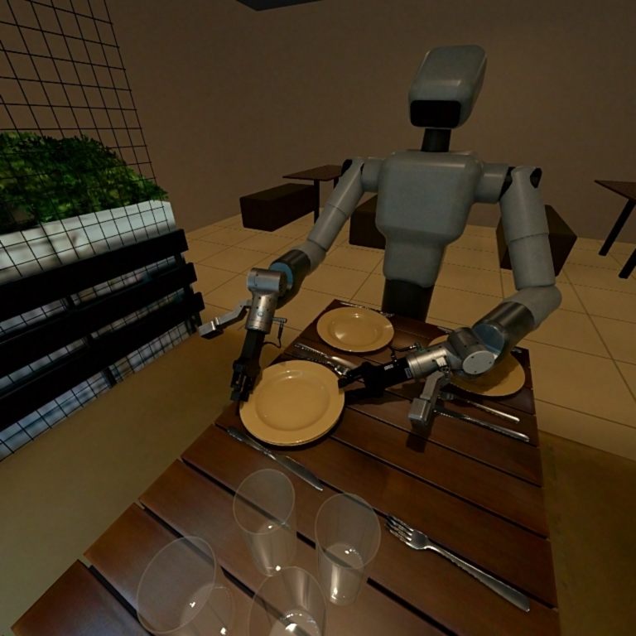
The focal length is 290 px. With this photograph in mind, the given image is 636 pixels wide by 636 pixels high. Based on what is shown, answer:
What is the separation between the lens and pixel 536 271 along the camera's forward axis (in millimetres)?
699

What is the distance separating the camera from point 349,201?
2.942 ft

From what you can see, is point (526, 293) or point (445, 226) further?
point (445, 226)

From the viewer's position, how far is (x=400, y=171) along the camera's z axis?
78.0 centimetres

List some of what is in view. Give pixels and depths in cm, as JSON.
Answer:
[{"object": "clear glass", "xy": [177, 588], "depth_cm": 34.6}, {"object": "yellow plate", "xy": [282, 401], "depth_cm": 64.3}, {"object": "silver utensil", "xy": [516, 596], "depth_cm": 38.3}]

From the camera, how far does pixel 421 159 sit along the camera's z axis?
754mm

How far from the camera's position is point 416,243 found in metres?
0.870

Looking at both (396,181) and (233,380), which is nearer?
(233,380)

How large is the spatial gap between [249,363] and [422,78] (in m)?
0.740

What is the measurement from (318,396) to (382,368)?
159mm

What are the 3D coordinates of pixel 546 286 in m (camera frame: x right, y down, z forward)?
(0.550, -0.077, 0.697)

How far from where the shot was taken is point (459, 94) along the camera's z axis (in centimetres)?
62.9

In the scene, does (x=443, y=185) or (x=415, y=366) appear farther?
(x=443, y=185)

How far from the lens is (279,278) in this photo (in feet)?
2.080

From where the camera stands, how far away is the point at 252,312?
24.62 inches

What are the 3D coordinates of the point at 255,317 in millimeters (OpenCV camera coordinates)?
(-134, -1, 619)

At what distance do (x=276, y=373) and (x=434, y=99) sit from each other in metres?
0.728

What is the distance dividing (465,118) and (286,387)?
75.8cm
